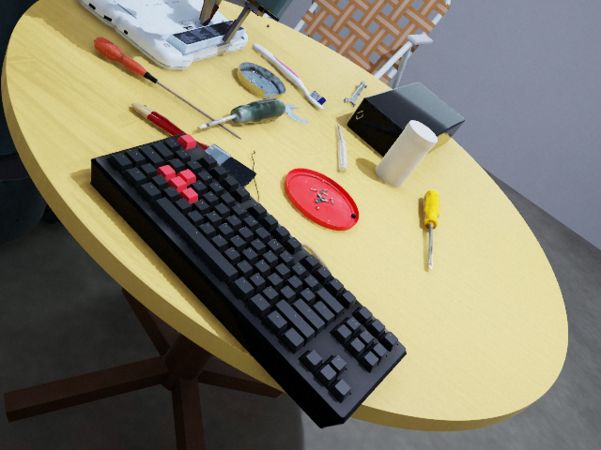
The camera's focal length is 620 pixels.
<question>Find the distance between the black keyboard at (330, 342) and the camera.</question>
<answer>0.620 m</answer>
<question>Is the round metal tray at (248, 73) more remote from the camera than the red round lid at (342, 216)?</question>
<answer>yes</answer>
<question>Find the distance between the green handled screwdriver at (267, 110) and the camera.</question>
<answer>0.941 m</answer>
